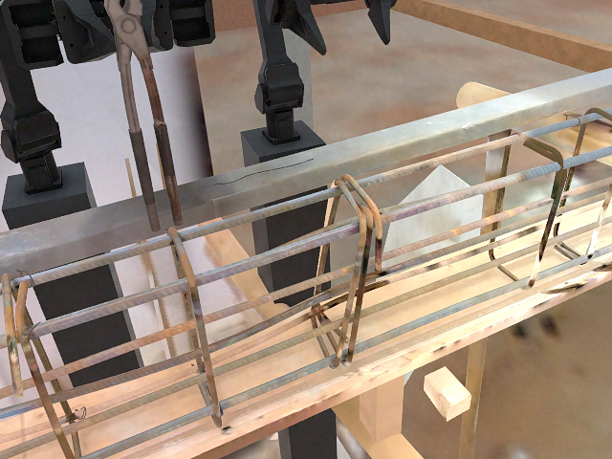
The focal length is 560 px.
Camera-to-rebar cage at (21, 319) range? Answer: The rebar cage at (21, 319) appears at a camera distance of 19.7 in.
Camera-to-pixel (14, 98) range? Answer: Pixel (14, 98) appears at a camera distance of 35.0 in.
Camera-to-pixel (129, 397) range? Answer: Pixel (129, 397) appears at a camera distance of 28.3 in.
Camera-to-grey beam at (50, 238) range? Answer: The grey beam at (50, 238) appears at a camera distance of 33.8 in.
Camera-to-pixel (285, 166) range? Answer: Pixel (285, 166) appears at a camera distance of 40.1 in.
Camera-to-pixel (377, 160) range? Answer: Pixel (377, 160) appears at a camera distance of 42.0 in.
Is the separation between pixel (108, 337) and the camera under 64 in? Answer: Yes.
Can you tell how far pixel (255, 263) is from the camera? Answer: The image puts pixel (255, 263) at a depth of 23.0 in.
